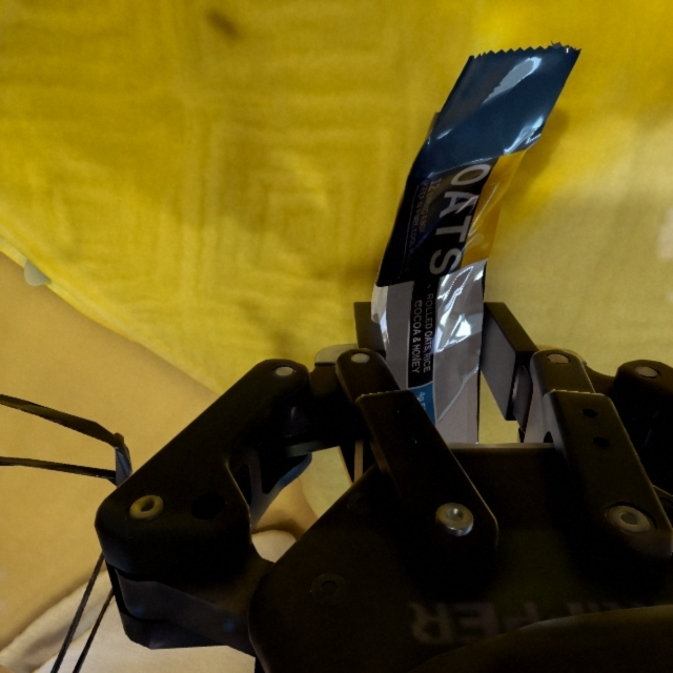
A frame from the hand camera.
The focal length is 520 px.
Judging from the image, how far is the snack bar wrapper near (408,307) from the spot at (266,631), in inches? 3.7 inches
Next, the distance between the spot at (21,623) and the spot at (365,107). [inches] 12.9 inches
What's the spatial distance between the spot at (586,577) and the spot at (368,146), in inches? 5.7 inches
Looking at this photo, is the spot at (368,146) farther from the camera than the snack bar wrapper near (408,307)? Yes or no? Yes
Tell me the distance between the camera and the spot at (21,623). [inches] 11.6 inches
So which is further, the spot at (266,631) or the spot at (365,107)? The spot at (365,107)
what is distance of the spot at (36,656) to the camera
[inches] 11.8 inches
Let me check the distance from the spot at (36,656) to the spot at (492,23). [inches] 15.1 inches
